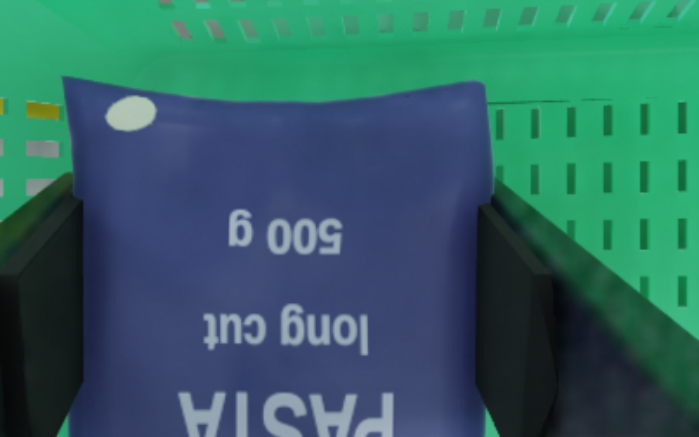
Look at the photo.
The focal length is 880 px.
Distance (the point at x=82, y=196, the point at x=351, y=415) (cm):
6
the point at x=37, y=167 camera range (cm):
17
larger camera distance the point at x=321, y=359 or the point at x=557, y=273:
point at x=321, y=359
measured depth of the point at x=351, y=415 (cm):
14
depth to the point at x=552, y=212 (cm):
19
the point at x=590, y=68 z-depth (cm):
19
